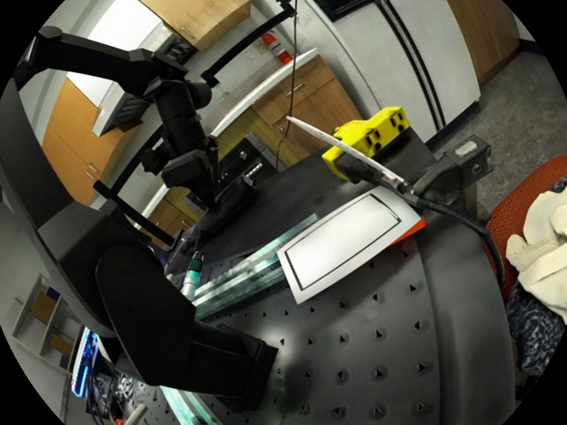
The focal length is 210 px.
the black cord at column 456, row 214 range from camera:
9cm
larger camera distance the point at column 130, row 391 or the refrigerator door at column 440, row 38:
the refrigerator door at column 440, row 38
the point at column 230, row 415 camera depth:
12cm
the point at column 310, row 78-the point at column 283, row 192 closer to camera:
the point at column 283, row 192
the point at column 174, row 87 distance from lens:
24cm
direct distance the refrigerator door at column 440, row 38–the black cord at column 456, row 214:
132cm
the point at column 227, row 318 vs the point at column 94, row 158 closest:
the point at column 227, row 318
